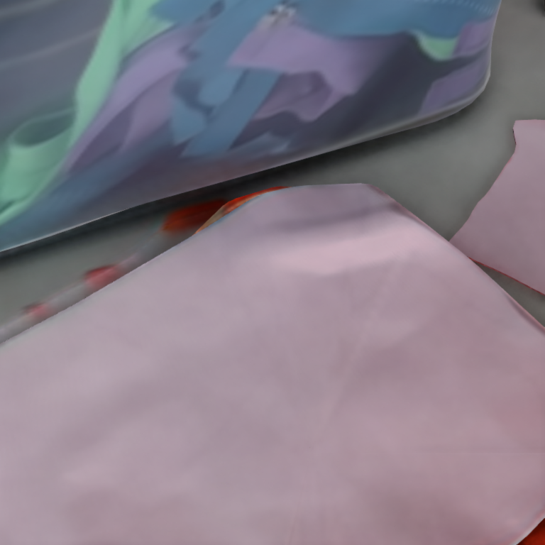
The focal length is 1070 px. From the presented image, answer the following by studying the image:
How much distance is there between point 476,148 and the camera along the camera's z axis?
0.40 meters

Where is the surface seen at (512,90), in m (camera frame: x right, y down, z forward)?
(0.093, -0.071, 0.417)

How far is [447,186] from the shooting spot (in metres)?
0.38

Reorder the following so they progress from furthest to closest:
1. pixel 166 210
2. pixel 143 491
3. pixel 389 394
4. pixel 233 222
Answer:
pixel 166 210, pixel 233 222, pixel 389 394, pixel 143 491

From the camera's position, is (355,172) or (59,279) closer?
(59,279)

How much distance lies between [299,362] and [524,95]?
16.8 centimetres

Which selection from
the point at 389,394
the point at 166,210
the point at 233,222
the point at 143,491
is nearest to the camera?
the point at 143,491

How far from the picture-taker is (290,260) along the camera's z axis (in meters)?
0.34

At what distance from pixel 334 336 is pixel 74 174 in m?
0.10

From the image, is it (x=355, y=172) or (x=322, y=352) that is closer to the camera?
(x=322, y=352)

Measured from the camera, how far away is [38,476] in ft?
0.92

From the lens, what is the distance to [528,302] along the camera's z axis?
353 millimetres

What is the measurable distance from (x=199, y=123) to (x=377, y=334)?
8.9cm

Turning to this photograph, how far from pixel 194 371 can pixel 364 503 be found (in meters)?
0.06

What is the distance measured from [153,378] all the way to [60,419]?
2.8 cm

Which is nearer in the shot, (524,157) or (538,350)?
(538,350)

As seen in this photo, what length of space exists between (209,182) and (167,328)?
0.229ft

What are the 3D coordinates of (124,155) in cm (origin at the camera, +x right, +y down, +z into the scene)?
(-4.7, -3.7, 34.1)

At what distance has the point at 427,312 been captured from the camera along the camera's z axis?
1.050 feet

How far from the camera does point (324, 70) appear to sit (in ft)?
1.14

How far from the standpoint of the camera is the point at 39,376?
302mm

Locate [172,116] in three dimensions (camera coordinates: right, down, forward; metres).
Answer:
(-0.031, -0.049, 0.334)

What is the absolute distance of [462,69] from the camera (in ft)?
1.24
